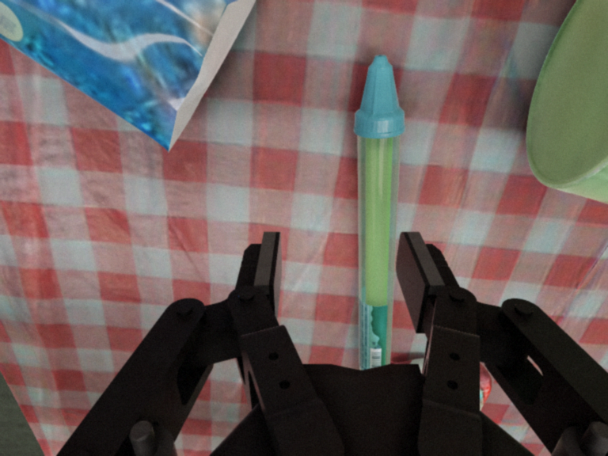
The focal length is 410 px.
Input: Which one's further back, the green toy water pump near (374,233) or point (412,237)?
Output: green toy water pump near (374,233)
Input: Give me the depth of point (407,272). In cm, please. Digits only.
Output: 16.0
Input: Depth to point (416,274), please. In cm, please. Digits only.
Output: 14.7
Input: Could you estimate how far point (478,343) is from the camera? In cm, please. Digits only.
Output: 10.7
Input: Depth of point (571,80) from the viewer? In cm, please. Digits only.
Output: 21.9
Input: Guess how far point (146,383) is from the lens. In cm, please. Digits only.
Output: 10.3
